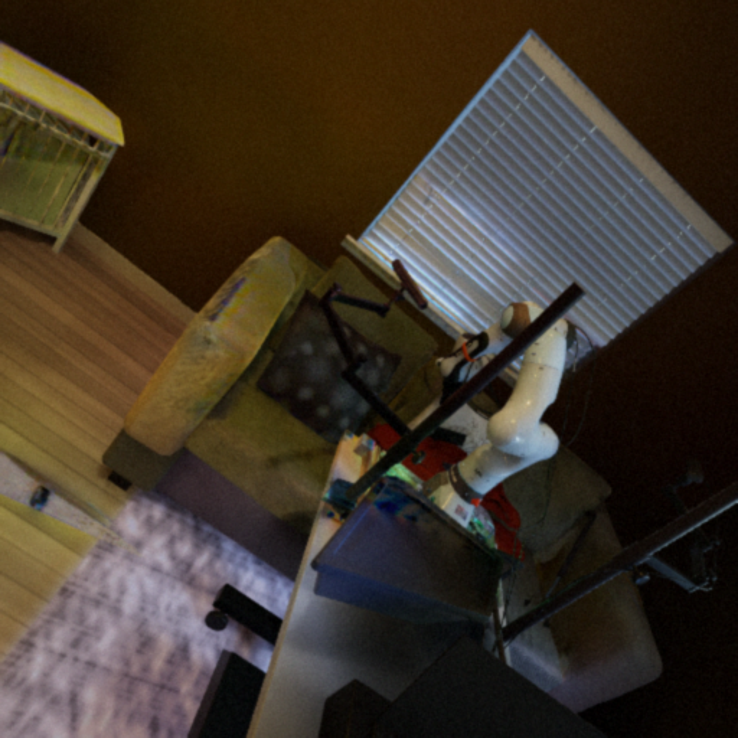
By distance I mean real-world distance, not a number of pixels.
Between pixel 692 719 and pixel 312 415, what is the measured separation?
209.3cm

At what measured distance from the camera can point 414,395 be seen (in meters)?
2.35

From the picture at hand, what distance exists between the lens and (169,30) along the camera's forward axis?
227.9 centimetres

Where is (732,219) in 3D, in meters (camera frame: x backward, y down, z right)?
(-2.314, -0.627, 1.529)

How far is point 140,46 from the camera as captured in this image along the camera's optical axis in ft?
7.61

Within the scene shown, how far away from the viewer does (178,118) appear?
242.7cm

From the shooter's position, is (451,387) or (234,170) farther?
(234,170)

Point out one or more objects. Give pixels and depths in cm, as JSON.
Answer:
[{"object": "long thin dark pole", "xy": [570, 555], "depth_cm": 239.1}]

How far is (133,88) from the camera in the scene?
2396 mm

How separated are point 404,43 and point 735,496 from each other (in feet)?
6.47

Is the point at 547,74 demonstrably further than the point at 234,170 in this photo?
No

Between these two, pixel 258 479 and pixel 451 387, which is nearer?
pixel 258 479

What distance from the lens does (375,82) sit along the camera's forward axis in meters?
2.26

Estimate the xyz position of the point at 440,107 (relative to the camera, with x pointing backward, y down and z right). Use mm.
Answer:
(-2272, -1079, 294)

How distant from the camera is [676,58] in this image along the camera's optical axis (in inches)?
82.41

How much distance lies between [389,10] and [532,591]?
245.7cm

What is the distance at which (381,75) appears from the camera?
7.379 feet

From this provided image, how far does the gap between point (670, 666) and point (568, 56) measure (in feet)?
8.92
